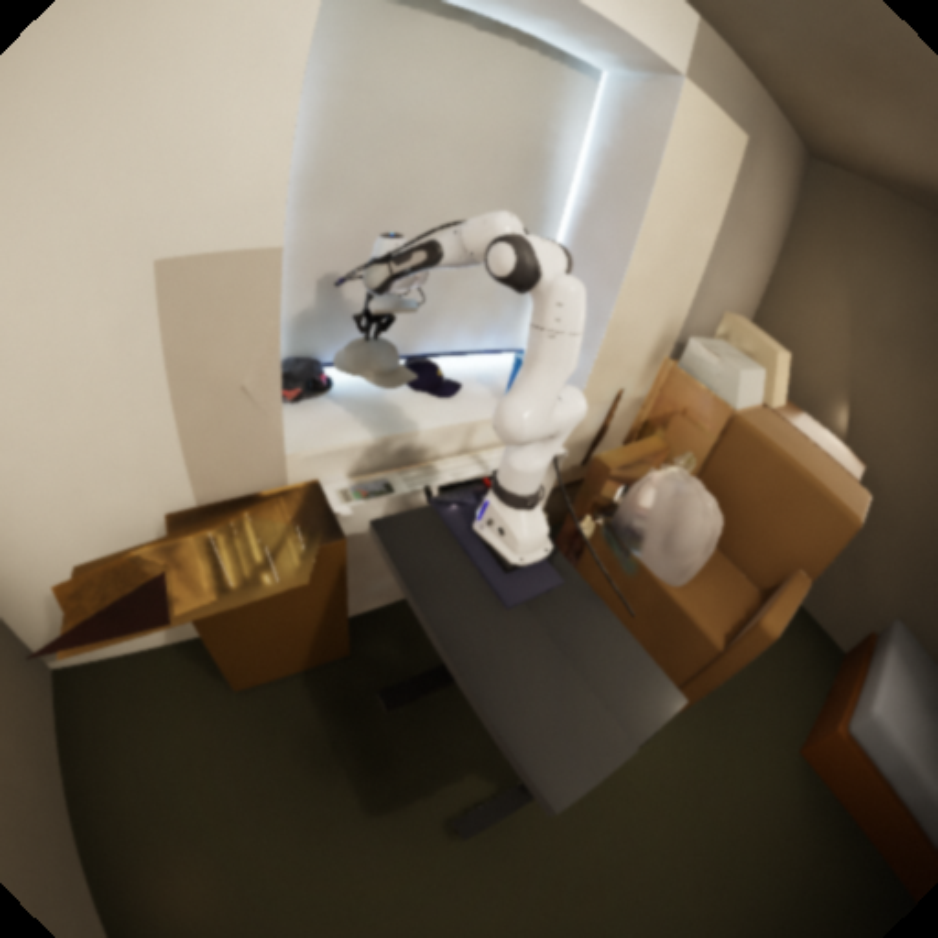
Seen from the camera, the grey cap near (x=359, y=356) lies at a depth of 4ft.
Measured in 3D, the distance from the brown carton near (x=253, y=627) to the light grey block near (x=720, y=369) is 7ft.
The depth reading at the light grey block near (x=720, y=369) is 6ft.
